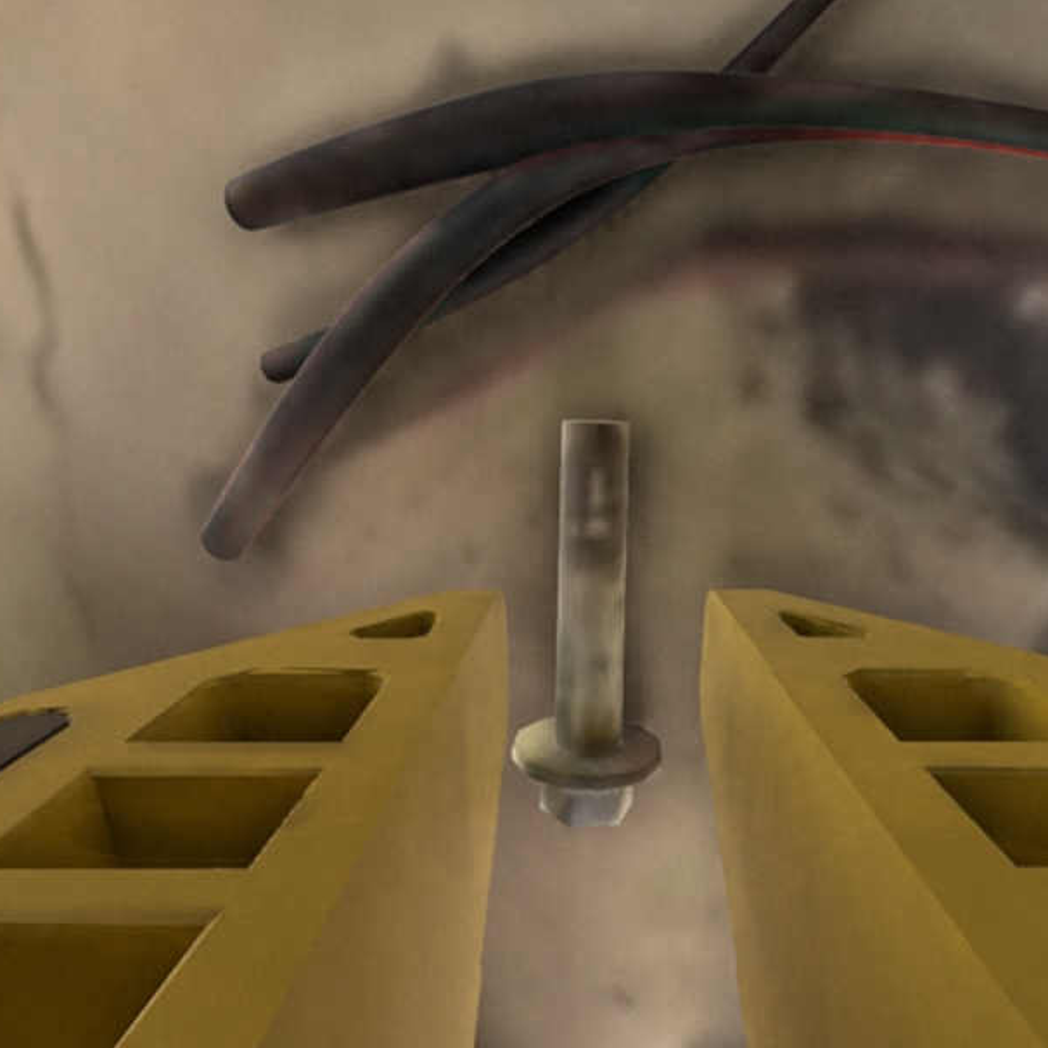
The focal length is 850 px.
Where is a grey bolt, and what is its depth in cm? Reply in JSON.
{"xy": [583, 780], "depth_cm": 7.7}
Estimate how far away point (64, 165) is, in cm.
11.0
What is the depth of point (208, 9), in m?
0.098
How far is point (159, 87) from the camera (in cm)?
10.3
